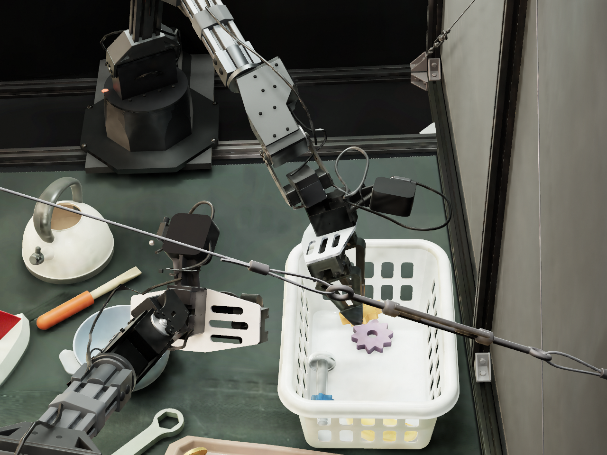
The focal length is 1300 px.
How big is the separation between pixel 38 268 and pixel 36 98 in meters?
0.408

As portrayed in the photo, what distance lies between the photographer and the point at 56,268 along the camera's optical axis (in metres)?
1.732

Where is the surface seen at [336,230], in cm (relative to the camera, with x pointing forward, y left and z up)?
(148.7, -3.8, -0.4)

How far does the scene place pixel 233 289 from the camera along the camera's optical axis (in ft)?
5.694

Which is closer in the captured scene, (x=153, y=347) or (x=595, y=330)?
(x=595, y=330)

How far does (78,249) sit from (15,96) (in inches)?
16.86

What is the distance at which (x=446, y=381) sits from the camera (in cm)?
146.6

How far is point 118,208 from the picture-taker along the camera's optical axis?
1.858 metres

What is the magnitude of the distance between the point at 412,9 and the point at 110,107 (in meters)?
0.488

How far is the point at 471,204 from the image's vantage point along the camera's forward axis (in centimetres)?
173.1

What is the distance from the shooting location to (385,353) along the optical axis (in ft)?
5.384

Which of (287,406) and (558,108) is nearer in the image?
(558,108)

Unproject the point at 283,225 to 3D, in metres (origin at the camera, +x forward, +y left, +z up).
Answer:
(1.823, 0.028, 0.002)

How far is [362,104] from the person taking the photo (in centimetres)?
201.9

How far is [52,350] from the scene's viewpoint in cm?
166.5

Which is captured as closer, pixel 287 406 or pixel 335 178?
pixel 287 406

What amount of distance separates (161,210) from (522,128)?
692mm
